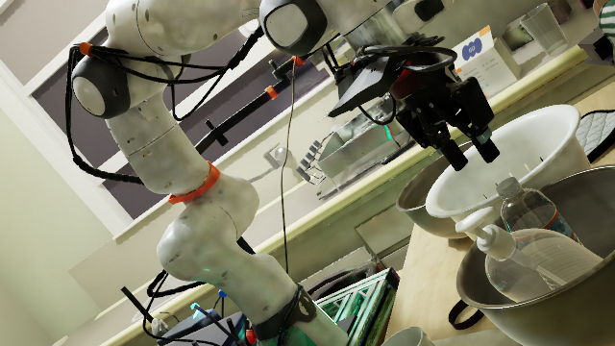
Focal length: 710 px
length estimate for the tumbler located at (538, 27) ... 0.14 m
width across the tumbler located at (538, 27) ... 0.07 m
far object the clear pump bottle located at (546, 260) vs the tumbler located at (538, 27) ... The tumbler
